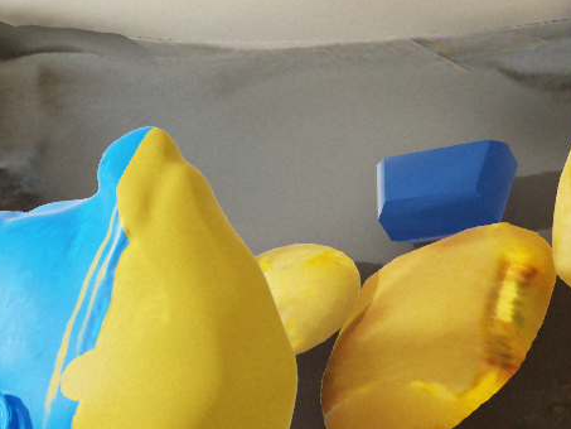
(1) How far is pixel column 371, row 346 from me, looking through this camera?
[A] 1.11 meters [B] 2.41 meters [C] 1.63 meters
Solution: B
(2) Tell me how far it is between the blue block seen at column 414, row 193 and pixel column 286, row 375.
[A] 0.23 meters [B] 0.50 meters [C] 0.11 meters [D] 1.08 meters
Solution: B
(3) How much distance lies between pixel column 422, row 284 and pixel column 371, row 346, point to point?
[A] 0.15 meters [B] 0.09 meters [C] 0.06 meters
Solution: B
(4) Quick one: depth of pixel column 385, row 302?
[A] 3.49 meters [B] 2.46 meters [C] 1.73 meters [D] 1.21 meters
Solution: B
